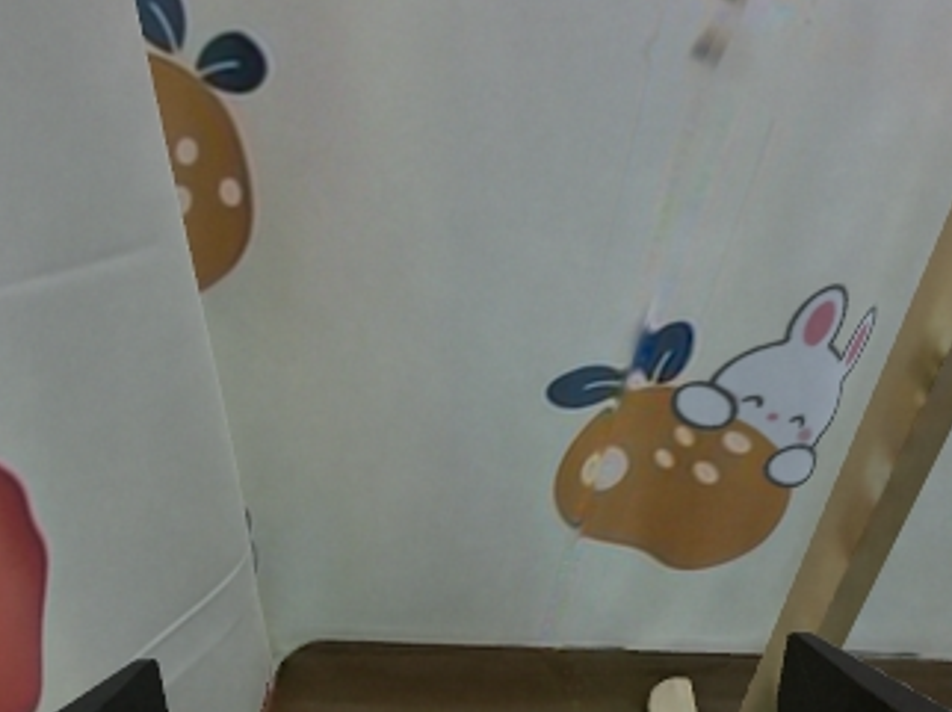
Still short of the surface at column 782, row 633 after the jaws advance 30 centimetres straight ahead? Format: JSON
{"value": false}
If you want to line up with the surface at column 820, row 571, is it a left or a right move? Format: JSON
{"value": "right"}
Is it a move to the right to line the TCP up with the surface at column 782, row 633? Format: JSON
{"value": true}
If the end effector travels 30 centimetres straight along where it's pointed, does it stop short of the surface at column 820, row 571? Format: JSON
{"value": false}
